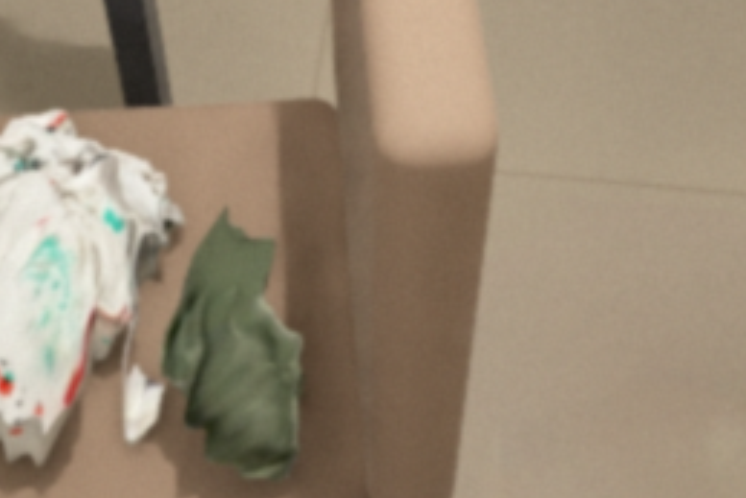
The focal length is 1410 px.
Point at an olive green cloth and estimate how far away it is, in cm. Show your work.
Pixel: (263, 381)
Endpoints: (233, 225), (233, 466)
Size in the image = 466 - 225 = 241 px
Actual size ≈ 17.7 cm
Distance from the camera = focal length · actual size / size in the image = 1410 · 17.7 / 241 = 103.6 cm
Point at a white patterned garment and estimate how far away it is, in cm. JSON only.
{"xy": [18, 274], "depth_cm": 102.9}
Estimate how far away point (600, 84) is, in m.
1.891
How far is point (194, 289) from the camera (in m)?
1.021
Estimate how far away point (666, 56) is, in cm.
192.1
